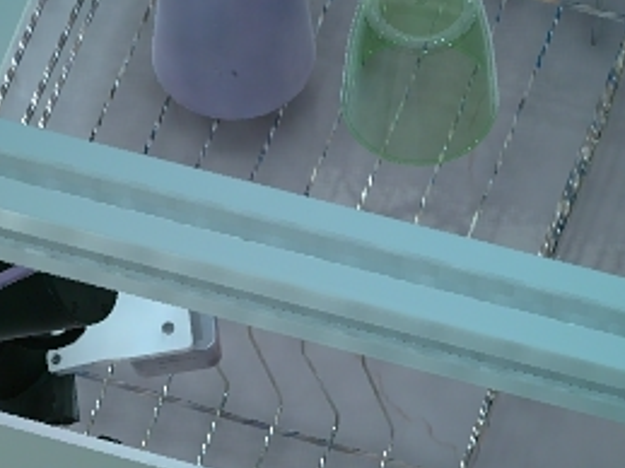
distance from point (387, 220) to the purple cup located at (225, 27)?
The distance is about 1.17 meters.
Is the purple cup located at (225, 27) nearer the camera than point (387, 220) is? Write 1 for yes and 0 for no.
0
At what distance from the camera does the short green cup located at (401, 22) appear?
About 2.54 meters from the camera.
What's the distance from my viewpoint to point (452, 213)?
Roughly 2.62 meters from the viewpoint.
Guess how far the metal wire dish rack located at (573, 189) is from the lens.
Close to 2.53 meters.
